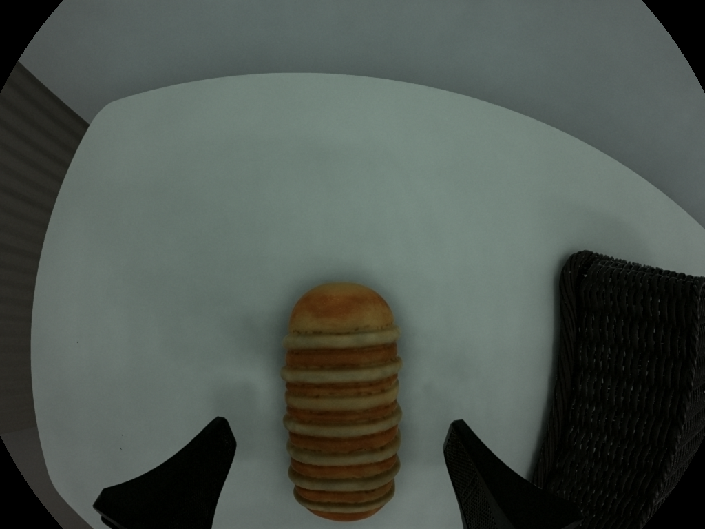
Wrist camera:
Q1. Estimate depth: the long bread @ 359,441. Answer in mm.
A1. 112mm

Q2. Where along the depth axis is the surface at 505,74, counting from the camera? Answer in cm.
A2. 16.5cm

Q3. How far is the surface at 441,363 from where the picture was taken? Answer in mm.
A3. 151mm

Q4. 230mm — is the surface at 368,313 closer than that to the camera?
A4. yes

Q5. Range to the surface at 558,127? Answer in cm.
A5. 19.8cm

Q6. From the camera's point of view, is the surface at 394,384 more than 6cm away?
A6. yes

